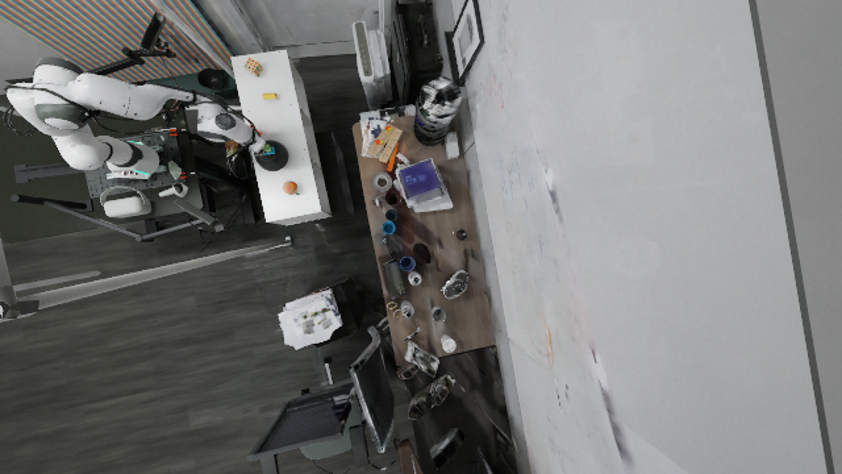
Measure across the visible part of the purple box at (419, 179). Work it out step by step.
True size ≈ 18.0 cm
Edges: (402, 186), (435, 174)
Size in the image = sqrt((435 - 402)^2 + (186 - 174)^2) = 35 px
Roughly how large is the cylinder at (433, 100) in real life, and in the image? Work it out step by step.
True size ≈ 20.6 cm
Edges: (418, 100), (461, 100)
Size in the image = 461 - 418 = 43 px
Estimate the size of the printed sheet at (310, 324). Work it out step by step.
True size ≈ 31.6 cm
Edges: (284, 338), (333, 313)
Size in the image = sqrt((333 - 284)^2 + (338 - 313)^2) = 55 px
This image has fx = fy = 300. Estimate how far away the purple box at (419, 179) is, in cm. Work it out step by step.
Distance = focal length * true size / size in the image = 300 * 18.0 / 35 = 154.3 cm
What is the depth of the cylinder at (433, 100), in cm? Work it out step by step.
Distance = focal length * true size / size in the image = 300 * 20.6 / 43 = 143.7 cm
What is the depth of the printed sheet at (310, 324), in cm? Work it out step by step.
Distance = focal length * true size / size in the image = 300 * 31.6 / 55 = 172.4 cm
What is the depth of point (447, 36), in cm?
162.5
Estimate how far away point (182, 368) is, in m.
2.310
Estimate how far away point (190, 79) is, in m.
2.172
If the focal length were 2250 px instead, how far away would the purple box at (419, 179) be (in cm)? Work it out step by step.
Distance = focal length * true size / size in the image = 2250 * 18.0 / 35 = 1157.1 cm
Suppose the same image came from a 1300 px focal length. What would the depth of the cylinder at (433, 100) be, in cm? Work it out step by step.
Distance = focal length * true size / size in the image = 1300 * 20.6 / 43 = 622.8 cm
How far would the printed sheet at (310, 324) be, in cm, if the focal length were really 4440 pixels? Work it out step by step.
Distance = focal length * true size / size in the image = 4440 * 31.6 / 55 = 2551.0 cm
